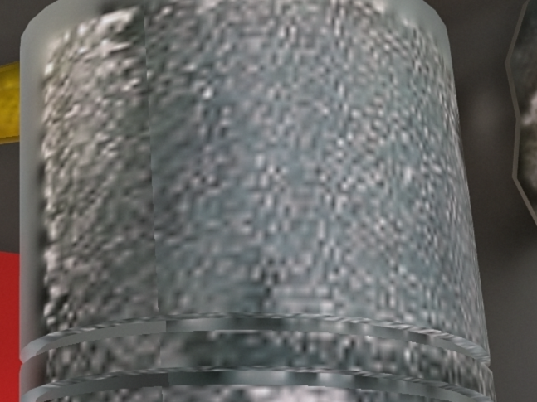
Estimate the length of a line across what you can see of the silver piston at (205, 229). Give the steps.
Physical size: about 5.7 cm
Opposite edges: (20, 229), (473, 229)
Size in the image = 473 - 20 = 453 px
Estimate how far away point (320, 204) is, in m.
0.099
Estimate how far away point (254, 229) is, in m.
0.097
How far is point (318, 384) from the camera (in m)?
0.093
